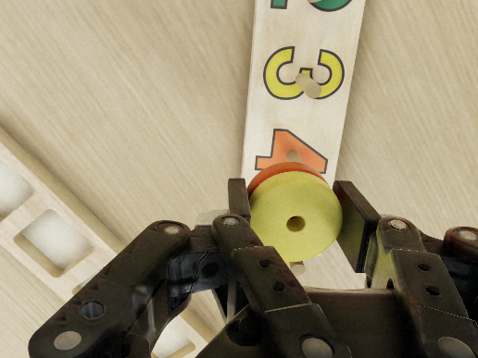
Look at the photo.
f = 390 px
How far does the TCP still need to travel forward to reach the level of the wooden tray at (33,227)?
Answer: 6.6 cm.
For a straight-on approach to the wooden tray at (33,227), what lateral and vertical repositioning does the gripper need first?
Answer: 14.8 cm to the left, then 5.4 cm down.
